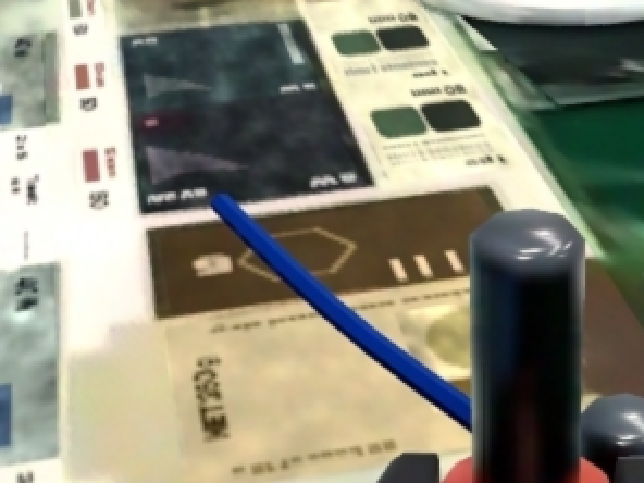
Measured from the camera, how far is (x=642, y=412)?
0.385ft

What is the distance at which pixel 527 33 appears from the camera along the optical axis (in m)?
0.940

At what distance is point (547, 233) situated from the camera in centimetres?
9.8

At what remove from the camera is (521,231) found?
99 millimetres

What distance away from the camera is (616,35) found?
928 millimetres

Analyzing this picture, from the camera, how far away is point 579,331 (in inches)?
3.99

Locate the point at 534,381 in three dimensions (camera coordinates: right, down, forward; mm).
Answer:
(14, 9, 100)

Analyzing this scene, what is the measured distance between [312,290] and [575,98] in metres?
0.697

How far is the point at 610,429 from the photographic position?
4.55 inches

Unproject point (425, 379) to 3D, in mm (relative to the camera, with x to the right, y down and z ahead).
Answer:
(11, 14, 156)

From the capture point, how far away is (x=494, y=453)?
0.104m

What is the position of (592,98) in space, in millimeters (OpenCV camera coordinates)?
(155, -82, 848)

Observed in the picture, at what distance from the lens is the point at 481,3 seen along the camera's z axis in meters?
0.956
